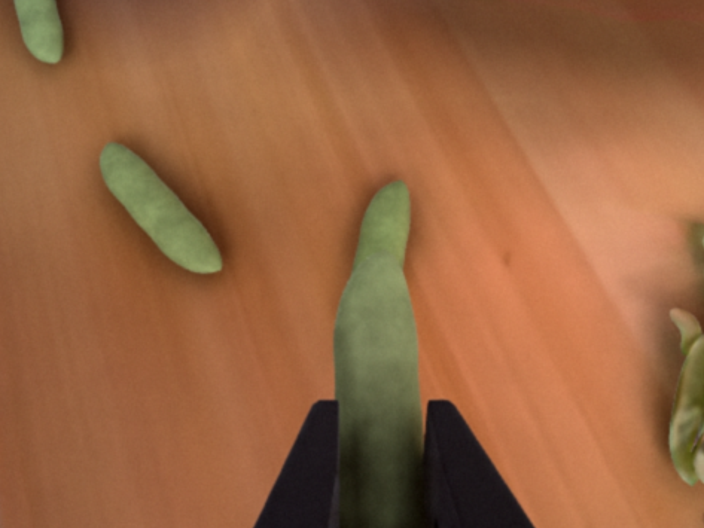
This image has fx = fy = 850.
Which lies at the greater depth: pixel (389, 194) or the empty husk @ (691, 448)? pixel (389, 194)
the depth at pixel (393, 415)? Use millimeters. approx. 118 millimeters
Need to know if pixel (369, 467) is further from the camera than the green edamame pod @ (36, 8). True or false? false
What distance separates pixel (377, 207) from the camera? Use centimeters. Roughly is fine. approx. 22 centimeters
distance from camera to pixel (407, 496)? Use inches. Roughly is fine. approx. 4 inches
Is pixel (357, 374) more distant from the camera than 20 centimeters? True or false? false
